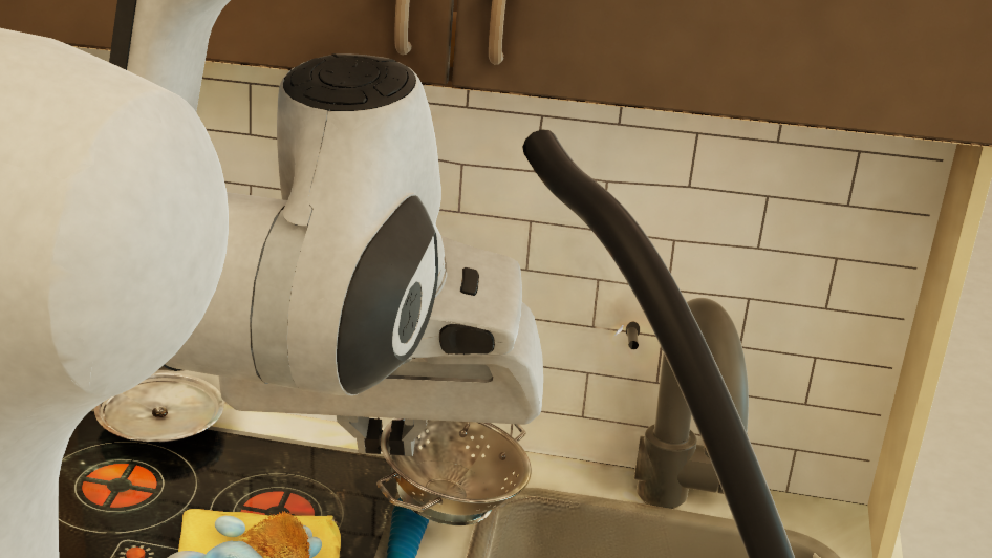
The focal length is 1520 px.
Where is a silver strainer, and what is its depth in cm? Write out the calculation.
Pixel: (470, 496)
Endpoints: (391, 470), (530, 476)
Size in pixels = √((530 − 391)² + (476 − 470)²) = 139 px
Physical size ≈ 9.3 cm
Distance from the camera = focal length × physical size ÷ size in pixels = 1520 × 9.3 ÷ 139 = 101.7 cm
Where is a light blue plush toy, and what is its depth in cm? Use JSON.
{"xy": [278, 539], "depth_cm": 94.7}
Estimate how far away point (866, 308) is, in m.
0.993
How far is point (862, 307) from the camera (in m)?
0.994
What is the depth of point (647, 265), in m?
0.437
